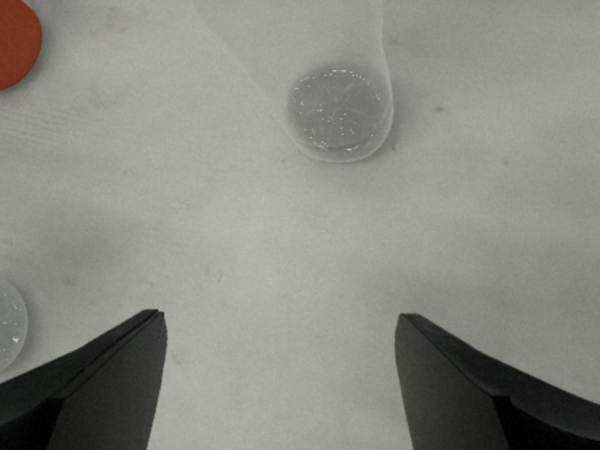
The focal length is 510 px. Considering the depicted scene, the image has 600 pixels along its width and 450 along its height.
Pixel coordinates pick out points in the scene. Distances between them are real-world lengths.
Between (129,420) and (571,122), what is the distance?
0.239 m

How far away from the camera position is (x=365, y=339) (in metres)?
0.249

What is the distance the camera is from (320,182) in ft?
0.888

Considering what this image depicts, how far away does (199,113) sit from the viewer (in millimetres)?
294

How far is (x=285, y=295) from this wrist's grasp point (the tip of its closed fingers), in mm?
126

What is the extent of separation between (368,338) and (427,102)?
0.409 feet

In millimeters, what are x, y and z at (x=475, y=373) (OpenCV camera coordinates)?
(31, 26, 91)

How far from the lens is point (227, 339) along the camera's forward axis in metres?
0.263

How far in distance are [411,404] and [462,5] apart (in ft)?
0.747

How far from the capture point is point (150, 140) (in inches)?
11.68

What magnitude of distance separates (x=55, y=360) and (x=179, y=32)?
256 millimetres

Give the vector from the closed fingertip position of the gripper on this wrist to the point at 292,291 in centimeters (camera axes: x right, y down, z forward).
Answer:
(0.1, 1.2, 12.5)

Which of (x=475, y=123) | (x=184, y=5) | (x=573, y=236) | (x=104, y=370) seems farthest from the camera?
(x=184, y=5)

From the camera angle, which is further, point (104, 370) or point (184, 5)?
point (184, 5)

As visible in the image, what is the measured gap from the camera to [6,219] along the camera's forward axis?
30.5 cm

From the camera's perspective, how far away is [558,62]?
0.259 m

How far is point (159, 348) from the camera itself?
0.136 meters

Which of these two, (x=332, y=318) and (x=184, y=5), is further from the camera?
(x=184, y=5)

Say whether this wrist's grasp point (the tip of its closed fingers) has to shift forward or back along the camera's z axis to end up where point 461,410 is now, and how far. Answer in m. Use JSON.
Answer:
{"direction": "back", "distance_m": 0.047}

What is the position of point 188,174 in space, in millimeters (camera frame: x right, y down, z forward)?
(-63, -29, 287)

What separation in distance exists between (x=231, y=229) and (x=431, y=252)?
0.105 meters

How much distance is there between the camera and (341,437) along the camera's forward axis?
24.2 cm

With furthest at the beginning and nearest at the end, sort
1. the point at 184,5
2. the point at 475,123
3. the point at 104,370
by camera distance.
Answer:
the point at 184,5 > the point at 475,123 > the point at 104,370

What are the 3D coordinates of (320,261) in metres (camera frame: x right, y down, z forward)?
(0.010, 0.019, 0.262)

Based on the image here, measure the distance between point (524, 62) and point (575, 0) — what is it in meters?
0.042

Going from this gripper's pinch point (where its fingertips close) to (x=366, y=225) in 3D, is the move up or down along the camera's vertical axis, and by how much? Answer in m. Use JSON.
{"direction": "up", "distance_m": 0.022}

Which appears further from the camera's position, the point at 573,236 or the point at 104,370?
the point at 573,236
